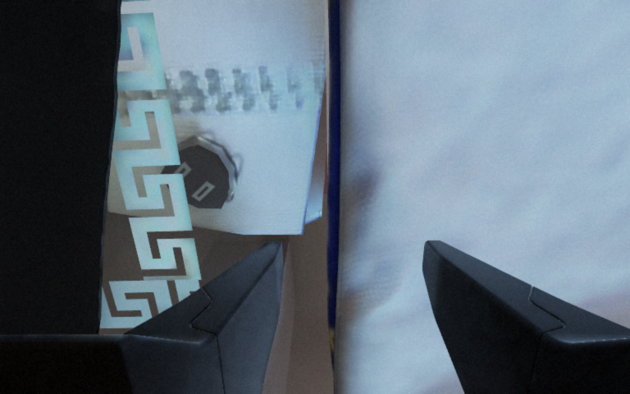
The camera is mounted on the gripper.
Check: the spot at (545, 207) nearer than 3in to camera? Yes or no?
no
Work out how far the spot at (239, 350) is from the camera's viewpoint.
2.8in
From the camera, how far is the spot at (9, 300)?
8.2in
